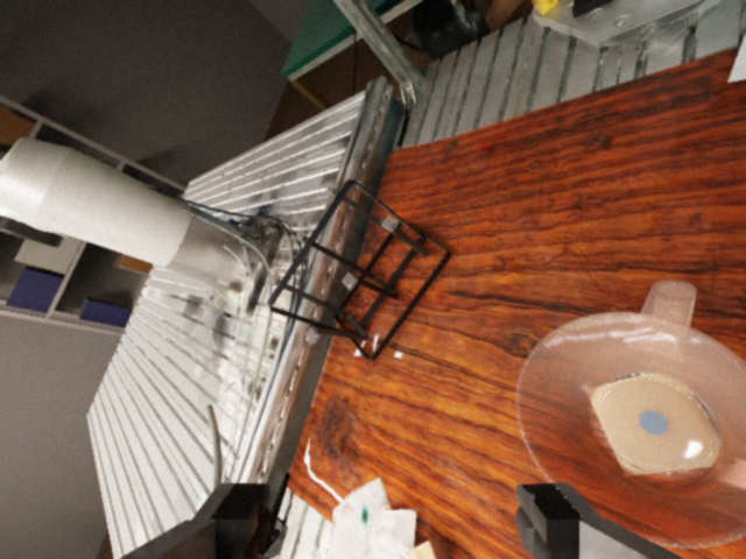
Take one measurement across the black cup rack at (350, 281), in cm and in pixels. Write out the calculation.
Physical size ~ 19.6 cm
Opposite edges: (296, 235), (407, 316)
Size in pixels = sqrt((407 - 296)**2 + (316 - 235)**2) = 137 px
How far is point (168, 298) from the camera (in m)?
1.074
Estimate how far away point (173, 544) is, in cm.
7.4
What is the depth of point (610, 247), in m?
0.333
